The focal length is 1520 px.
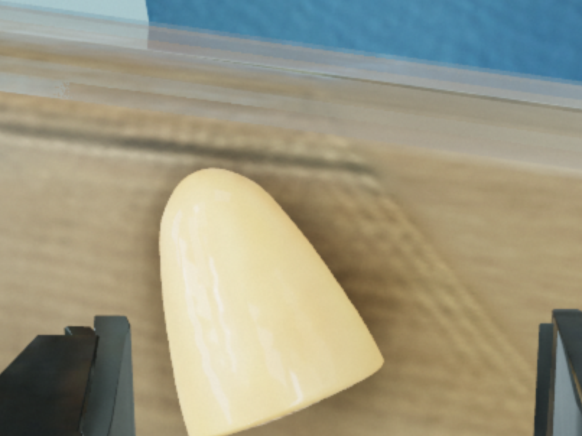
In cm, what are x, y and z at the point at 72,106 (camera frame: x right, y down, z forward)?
(-3.9, -2.0, 27.7)

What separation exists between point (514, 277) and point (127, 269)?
72 mm

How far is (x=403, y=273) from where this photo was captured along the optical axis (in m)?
0.280

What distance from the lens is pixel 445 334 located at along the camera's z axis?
0.282m

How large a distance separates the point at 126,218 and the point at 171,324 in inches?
1.12

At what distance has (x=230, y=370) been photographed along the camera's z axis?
9.91 inches

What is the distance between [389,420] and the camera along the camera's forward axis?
288mm

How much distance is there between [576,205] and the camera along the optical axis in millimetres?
274

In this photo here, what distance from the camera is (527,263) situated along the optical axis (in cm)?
27.7

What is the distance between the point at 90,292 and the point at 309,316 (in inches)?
2.04

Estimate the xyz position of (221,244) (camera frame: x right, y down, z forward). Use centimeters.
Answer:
(-1.2, 0.5, 25.6)

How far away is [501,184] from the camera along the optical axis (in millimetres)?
274

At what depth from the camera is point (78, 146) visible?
0.914 ft
